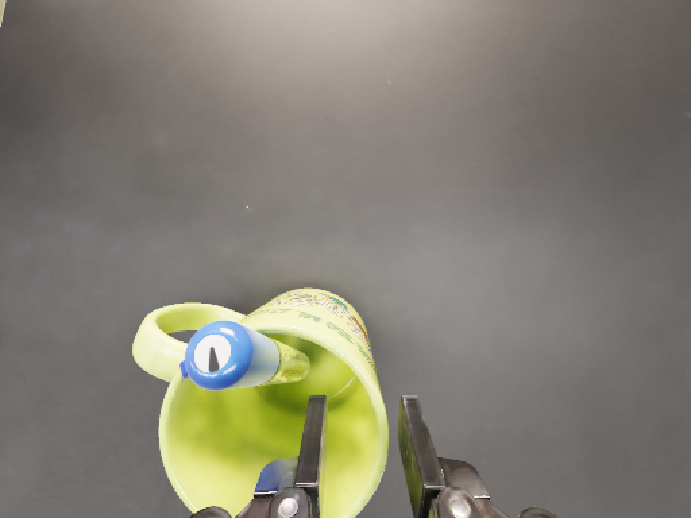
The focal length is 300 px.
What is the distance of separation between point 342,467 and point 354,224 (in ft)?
0.442

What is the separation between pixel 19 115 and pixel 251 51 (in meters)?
0.161

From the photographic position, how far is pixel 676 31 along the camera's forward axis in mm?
193

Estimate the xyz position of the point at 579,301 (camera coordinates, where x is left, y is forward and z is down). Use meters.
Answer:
(-0.158, 0.203, 0.029)

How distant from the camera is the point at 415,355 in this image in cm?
20.7

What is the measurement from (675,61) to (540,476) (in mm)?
289

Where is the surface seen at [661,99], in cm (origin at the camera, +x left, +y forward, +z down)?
(-20.5, 19.5, -10.4)

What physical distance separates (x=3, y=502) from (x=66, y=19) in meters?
0.338

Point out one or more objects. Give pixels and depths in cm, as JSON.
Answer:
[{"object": "whiteboard marker", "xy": [297, 364], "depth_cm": 14.4}]

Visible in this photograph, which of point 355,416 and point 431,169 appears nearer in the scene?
point 355,416

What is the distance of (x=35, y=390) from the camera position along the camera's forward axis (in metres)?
0.212

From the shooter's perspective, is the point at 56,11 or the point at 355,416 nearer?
the point at 355,416

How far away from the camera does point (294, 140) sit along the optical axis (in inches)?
7.87

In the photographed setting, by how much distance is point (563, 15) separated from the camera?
0.634 feet

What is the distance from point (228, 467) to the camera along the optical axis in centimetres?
13.5

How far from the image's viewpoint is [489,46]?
0.640 feet

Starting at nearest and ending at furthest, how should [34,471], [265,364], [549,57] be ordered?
[265,364] < [549,57] < [34,471]

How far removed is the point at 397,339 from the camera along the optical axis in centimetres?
20.6
